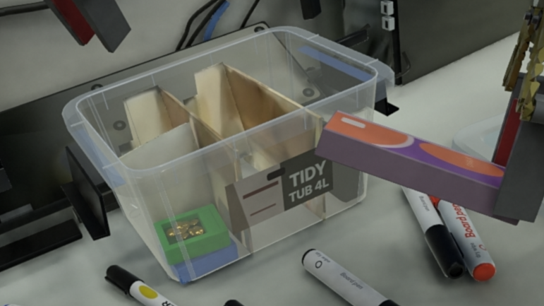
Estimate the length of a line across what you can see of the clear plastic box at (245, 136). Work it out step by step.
Actual size ~ 23.5 cm
Edges: (115, 198), (390, 68)
Size in pixels = sqrt((390 - 115)**2 + (198 - 68)**2) = 304 px
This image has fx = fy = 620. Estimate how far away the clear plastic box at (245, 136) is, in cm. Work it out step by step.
Distance = focal length * actual size / size in pixels = 620 * 23.5 / 304 = 47.9 cm
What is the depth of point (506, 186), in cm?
34.9
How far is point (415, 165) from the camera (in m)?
0.36
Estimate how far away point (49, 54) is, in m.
0.64
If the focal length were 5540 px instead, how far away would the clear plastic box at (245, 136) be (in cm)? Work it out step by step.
Distance = focal length * actual size / size in pixels = 5540 * 23.5 / 304 = 428.3 cm
